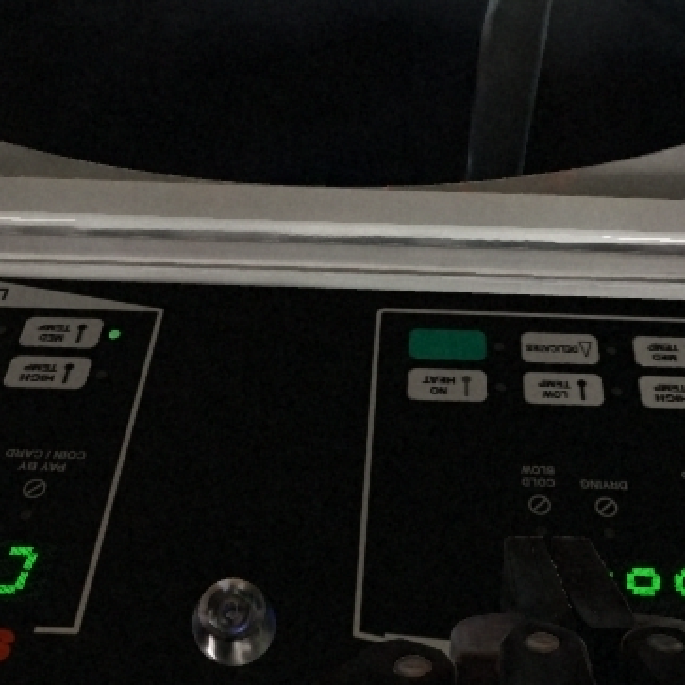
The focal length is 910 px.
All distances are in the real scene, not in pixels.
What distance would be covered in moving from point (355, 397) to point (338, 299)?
0.129 ft

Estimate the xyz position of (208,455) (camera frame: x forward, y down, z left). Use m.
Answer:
(0.250, 0.031, 0.037)

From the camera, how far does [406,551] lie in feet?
0.75

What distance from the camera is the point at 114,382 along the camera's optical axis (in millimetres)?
268

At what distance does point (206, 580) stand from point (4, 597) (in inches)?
1.92

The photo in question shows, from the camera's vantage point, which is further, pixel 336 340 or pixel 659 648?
pixel 336 340

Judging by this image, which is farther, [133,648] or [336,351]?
[336,351]

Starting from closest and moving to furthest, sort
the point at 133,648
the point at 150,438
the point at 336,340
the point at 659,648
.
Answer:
the point at 659,648 → the point at 133,648 → the point at 150,438 → the point at 336,340

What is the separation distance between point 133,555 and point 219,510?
0.080 feet

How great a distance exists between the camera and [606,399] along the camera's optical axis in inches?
10.19

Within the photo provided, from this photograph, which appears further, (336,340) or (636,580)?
(336,340)

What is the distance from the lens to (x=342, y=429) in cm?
25.4

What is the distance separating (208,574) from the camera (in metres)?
0.23

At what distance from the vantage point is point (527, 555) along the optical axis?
0.507 ft

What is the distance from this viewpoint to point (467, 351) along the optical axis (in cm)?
27.2

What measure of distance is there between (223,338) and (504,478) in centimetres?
9.5

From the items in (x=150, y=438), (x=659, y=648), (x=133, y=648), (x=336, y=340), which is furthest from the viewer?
(x=336, y=340)

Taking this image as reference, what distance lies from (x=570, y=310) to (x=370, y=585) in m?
0.11

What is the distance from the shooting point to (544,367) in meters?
0.27

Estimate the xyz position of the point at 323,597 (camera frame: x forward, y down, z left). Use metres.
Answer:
(0.220, 0.063, 0.005)

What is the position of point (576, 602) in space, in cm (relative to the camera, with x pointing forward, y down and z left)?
(13.8, 4.1, -3.7)

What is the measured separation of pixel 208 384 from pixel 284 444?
0.03 m

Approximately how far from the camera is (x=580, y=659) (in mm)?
114
